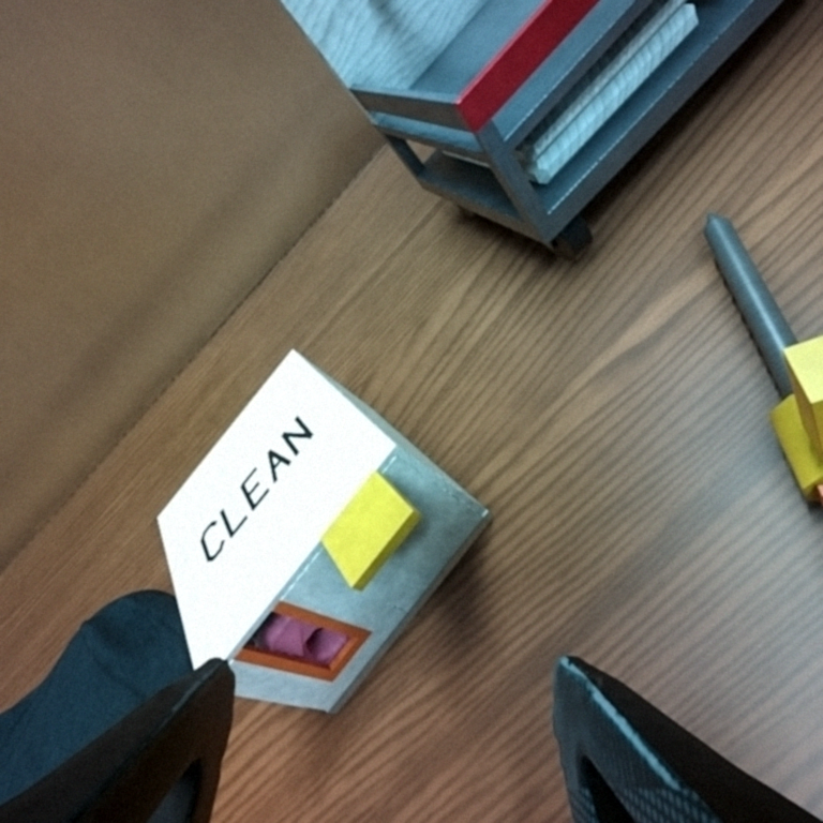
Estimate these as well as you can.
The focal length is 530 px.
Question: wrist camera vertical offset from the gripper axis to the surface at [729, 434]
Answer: Should be 0.8 centimetres up.

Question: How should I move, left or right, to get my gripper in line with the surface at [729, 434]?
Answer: That's right.

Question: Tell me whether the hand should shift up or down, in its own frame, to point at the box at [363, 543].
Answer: Go down.

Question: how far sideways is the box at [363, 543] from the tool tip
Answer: 1.0 centimetres left, approximately.

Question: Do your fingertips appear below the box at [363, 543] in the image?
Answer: Yes.

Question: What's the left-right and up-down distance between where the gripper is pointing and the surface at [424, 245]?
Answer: That's 2.0 centimetres right and 6.9 centimetres up.

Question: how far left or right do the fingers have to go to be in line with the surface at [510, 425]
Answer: Roughly 5.2 centimetres right for the surface at [510, 425].

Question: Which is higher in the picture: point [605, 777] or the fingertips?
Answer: The fingertips are higher in the picture.

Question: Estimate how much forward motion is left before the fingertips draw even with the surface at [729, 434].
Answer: Approximately 9.8 centimetres.

